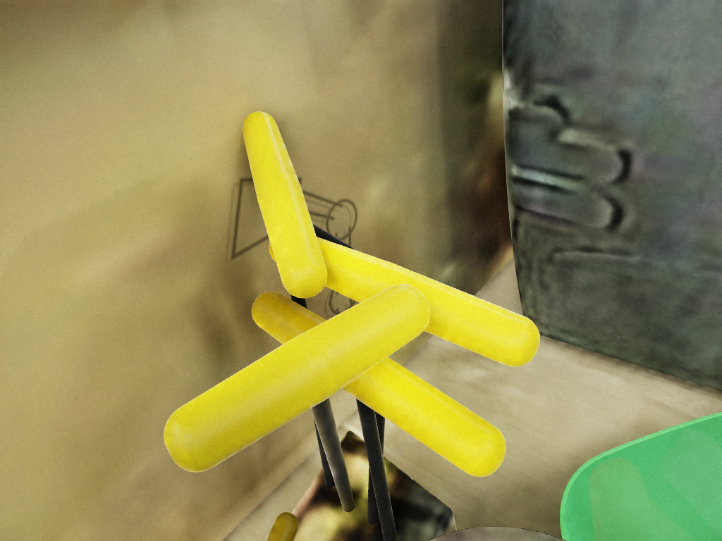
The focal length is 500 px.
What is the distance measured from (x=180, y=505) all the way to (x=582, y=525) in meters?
0.227

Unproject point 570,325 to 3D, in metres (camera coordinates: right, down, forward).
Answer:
(0.170, 0.045, 0.407)

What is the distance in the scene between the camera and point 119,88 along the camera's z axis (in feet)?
0.684

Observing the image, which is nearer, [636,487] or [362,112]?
[636,487]

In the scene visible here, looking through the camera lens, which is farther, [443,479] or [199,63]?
[443,479]

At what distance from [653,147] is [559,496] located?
0.741ft

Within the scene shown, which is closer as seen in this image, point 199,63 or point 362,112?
point 199,63

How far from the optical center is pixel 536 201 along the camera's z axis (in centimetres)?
35.6

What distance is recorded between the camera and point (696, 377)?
0.366 meters

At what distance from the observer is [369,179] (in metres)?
0.336

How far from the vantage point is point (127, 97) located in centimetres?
21.2

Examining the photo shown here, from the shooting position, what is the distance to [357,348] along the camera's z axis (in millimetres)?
145

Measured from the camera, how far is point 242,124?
25.5 centimetres

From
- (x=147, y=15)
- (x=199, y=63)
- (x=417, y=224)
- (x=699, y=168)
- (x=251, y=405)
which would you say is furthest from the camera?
(x=417, y=224)

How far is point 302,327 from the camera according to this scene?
0.687ft

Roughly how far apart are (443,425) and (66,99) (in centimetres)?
18.8

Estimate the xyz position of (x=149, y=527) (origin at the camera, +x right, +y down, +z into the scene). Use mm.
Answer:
(-123, 149, 291)

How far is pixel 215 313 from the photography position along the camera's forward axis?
0.279 meters

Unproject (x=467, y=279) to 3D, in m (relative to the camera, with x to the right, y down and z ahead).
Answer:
(0.102, 0.008, 0.478)

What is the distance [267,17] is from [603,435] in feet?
1.131

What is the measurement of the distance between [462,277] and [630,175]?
0.621 feet

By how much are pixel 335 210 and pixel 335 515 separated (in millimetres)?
179

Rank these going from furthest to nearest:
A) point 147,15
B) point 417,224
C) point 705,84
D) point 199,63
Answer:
point 417,224
point 705,84
point 199,63
point 147,15
